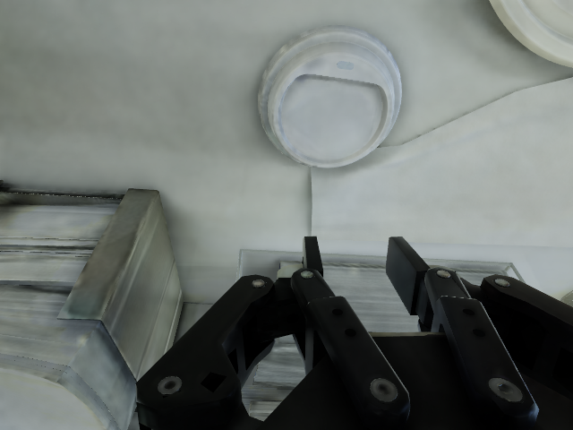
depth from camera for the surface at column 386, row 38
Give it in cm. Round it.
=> Depth: 19 centimeters.
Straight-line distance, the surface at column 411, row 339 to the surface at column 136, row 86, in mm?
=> They're about 205 millimeters apart.
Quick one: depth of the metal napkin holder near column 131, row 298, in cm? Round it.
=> I'd say 22 centimeters.
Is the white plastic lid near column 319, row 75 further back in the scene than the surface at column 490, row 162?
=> No.
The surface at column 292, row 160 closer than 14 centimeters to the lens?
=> No.
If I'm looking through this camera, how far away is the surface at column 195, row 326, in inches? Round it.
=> That's 4 inches.
